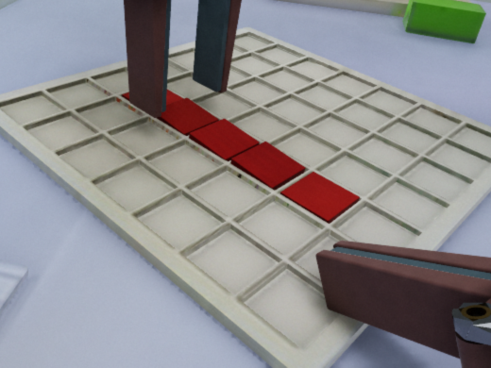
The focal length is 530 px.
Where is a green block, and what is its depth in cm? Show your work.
Pixel: (465, 28)
Endpoints: (406, 12), (481, 24)
Span in pixels = sqrt((481 - 406)^2 + (24 - 12)^2) = 76 px
Physical span: about 6.2 cm
Depth = focal length * physical span / span in pixels = 530 * 6.2 / 76 = 43.2 cm
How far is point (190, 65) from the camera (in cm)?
35.3
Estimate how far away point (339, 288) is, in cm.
17.5
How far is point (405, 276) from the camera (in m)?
0.149
